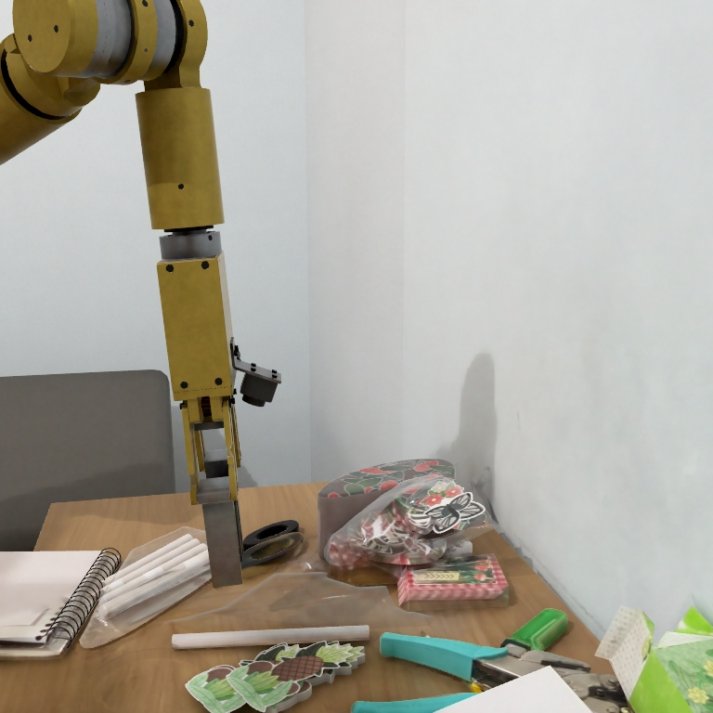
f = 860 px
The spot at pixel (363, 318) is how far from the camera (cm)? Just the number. 150.2
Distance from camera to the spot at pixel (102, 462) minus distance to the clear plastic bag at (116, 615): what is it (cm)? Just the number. 54.5
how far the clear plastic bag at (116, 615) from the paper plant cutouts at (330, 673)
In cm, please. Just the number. 18.8
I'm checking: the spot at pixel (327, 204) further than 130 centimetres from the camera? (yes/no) yes
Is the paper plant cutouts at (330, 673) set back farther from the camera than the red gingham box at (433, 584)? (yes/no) no
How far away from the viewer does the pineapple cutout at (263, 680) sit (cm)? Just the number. 59.8
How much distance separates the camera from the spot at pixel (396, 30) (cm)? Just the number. 120.3
